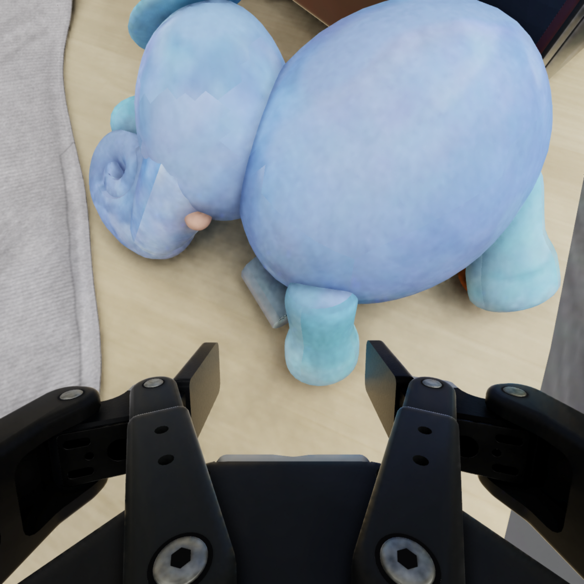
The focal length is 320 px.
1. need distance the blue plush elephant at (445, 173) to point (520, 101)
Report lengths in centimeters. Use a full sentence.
Between the blue plush elephant at (445, 173) and point (520, 101), the distance is 3.9 centimeters.
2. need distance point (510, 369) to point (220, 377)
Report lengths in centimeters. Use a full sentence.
Between point (510, 369) and point (220, 377), the distance is 18.2 centimeters.
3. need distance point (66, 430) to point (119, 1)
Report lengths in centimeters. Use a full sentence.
Between point (66, 430) and point (119, 1), the distance is 39.6 centimeters.
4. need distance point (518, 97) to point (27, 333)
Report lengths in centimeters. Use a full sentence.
Between point (518, 97) and point (27, 333), the distance is 28.9 centimeters.
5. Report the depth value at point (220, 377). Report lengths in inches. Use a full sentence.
Measured from the camera, point (220, 377) is 7.9 inches away.
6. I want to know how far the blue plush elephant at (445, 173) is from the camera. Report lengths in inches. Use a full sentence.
The distance between the lens and the blue plush elephant at (445, 173) is 4.5 inches.
